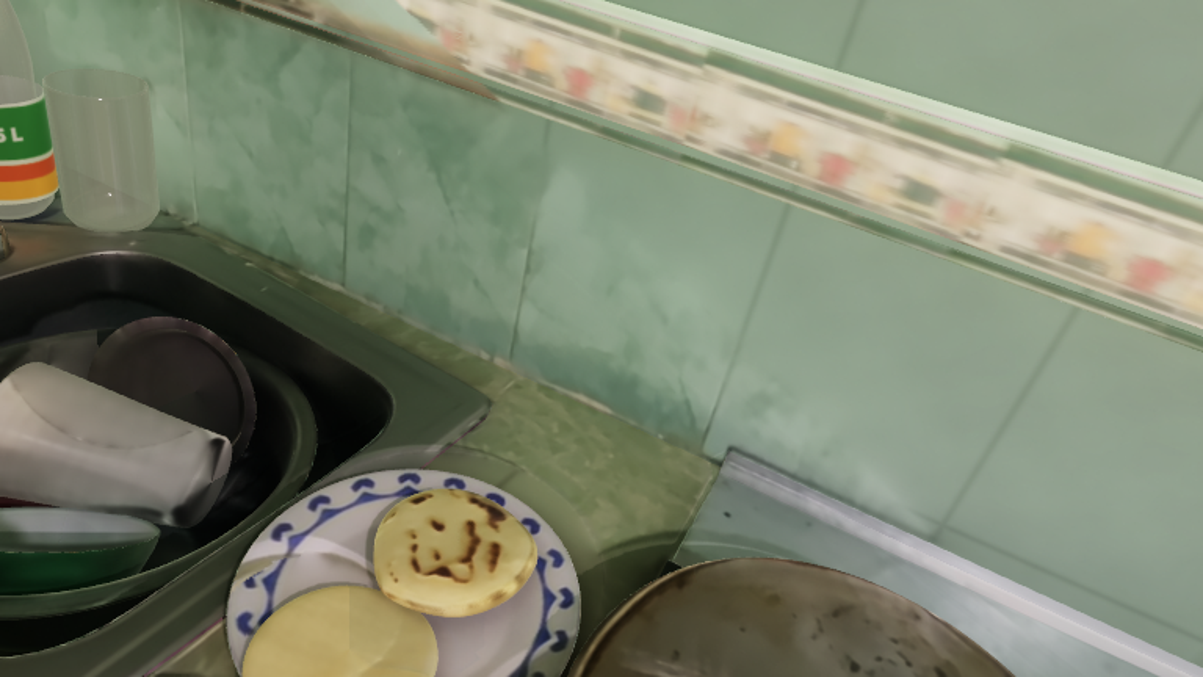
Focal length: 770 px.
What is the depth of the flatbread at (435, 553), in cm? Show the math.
True size ~ 10.7 cm
Opposite edges: (374, 553), (537, 553)
Apparent size = 537 - 374 = 163 px
Distance from the camera = focal length * true size / apparent size = 770 * 10.7 / 163 = 50.5 cm
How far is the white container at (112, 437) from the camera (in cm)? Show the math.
True size ~ 9.9 cm
Opposite edges: (99, 512), (120, 394)
Apparent size = sqrt((120 - 99)**2 + (512 - 394)**2) = 120 px
Distance from the camera = focal length * true size / apparent size = 770 * 9.9 / 120 = 63.5 cm
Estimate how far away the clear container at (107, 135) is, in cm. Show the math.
True size ~ 16.4 cm
Opposite edges: (93, 69), (111, 231)
Apparent size = sqrt((111 - 93)**2 + (231 - 69)**2) = 163 px
Distance from the camera = focal length * true size / apparent size = 770 * 16.4 / 163 = 77.5 cm
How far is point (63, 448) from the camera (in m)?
0.62
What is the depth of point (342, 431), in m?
0.73
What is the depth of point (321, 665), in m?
0.43
